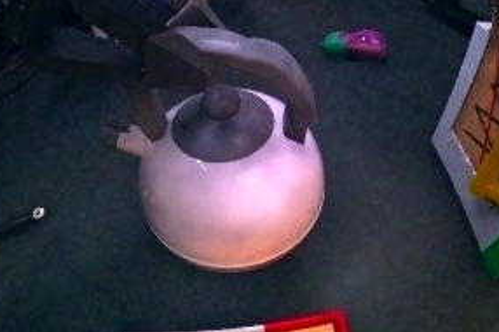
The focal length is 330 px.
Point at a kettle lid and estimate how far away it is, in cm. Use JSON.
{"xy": [232, 137], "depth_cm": 16.6}
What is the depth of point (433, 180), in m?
0.254
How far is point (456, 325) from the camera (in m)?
0.165
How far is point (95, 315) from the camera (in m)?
0.209
